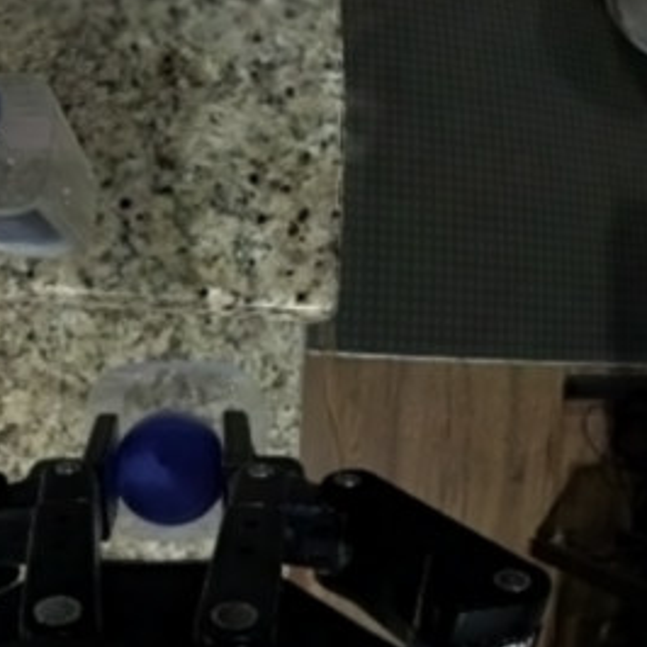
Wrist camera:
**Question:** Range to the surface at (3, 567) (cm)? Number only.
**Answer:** 13.1

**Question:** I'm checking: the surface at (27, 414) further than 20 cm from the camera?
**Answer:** yes

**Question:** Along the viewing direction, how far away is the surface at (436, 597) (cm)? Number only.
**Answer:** 10.3

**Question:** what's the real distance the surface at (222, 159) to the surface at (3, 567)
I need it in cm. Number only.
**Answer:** 30.9

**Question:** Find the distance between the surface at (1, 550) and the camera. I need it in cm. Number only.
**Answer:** 12.9

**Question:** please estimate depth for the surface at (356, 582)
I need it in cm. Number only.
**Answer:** 14.3

